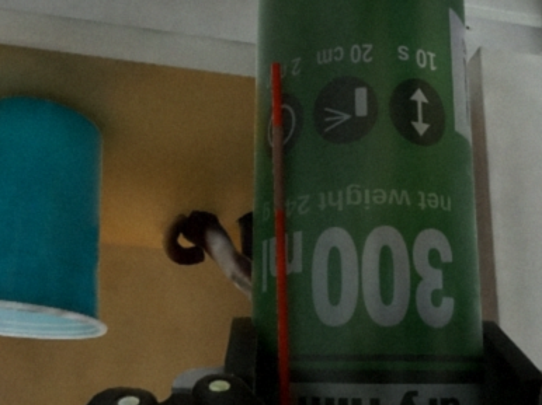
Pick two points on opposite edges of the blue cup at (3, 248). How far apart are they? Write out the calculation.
Real span ≈ 13.4 cm
Endpoints: (3, 97), (3, 335)
Apparent span = 335 − 97 = 238 px
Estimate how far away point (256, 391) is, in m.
0.147
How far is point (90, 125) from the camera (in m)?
0.306
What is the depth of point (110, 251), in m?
0.524
